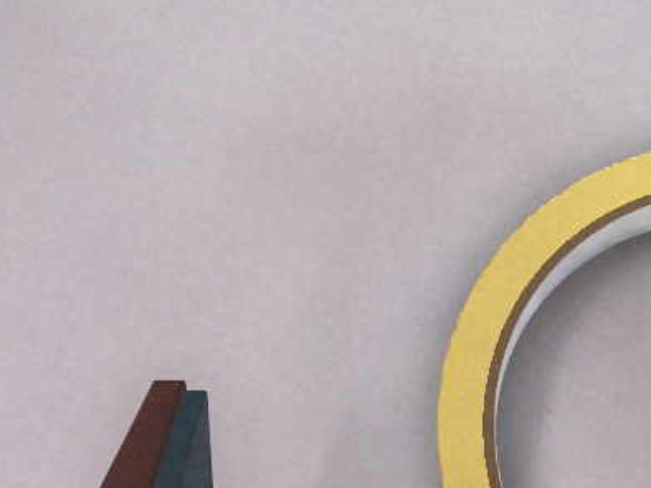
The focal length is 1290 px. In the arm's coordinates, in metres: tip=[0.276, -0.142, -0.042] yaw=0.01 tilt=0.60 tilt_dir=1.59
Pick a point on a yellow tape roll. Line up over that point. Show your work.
Yellow tape roll: at (567, 227)
Going straight down, the gripper lands at: (453, 423)
Error right in the image ≈ 0.018 m
Error up in the image ≈ 0.031 m
Image right, in the arm's axes = (cos(yaw), sin(yaw)) = (cos(0.01), sin(0.01)) = (1.000, 0.010)
Image up, in the arm's axes = (-sin(yaw), cos(yaw)) = (-0.010, 1.000)
Move = error right × image right + error up × image up = 0.018 × (1.000, 0.010) + 0.031 × (-0.010, 1.000) = (0.018, 0.031) m
Target = tip + move = (0.276, -0.142) + (0.018, 0.031) = (0.294, -0.111) m
Distance to move = √(0.018² + 0.031²) = 0.036 m
Lined up before the move (within 0.02 m)? 0.036 ≥ 0.02, so no
